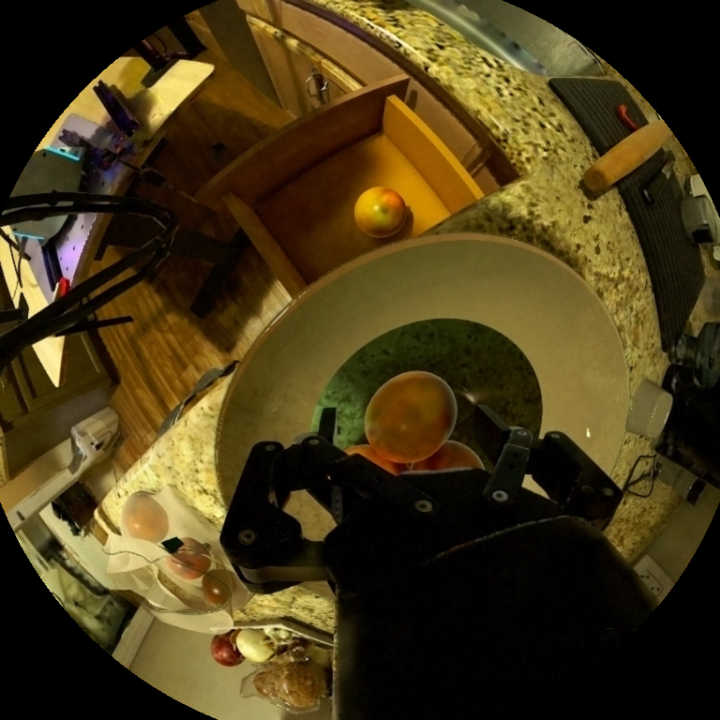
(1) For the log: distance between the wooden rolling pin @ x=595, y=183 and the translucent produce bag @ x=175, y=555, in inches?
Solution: 22.7 inches
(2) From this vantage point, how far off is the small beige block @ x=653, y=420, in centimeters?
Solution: 19.7 centimeters
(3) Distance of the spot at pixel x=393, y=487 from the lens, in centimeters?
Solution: 7.6 centimeters
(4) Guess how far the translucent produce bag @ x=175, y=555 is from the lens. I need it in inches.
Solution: 7.1 inches
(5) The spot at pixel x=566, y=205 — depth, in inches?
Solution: 7.1 inches
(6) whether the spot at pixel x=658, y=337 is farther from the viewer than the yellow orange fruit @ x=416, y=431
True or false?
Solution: True
